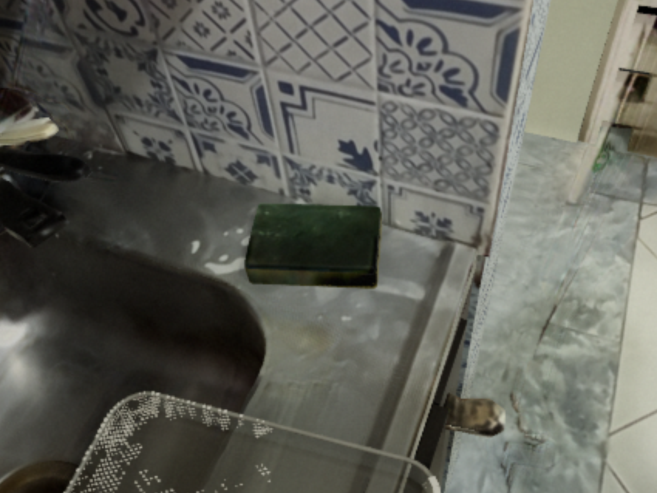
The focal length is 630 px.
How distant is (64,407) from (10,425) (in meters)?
0.05

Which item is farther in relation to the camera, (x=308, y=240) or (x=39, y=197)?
(x=39, y=197)

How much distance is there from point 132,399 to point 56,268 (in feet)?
0.79

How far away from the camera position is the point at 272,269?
1.646 ft

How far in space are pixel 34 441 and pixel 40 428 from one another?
1.3 cm

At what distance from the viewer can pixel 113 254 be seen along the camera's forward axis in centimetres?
55.6

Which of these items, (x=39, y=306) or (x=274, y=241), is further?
(x=39, y=306)

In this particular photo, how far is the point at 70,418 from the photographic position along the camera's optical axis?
626mm

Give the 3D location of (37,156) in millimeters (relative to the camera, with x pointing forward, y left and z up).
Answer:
(514, 233, 72)

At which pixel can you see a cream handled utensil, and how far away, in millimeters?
(34, 125), 559 millimeters

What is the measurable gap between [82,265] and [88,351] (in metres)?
0.12

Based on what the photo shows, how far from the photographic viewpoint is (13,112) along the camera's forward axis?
61.7 cm

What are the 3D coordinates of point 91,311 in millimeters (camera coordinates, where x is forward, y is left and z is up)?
(664, 245, -67)

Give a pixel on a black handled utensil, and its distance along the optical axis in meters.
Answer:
(28, 161), 0.516 meters

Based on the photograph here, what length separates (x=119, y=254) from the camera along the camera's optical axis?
55.4 centimetres

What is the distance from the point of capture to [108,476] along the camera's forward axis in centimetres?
43.1

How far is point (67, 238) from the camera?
571 mm

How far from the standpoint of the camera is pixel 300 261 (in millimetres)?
497

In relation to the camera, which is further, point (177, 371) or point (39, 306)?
point (39, 306)
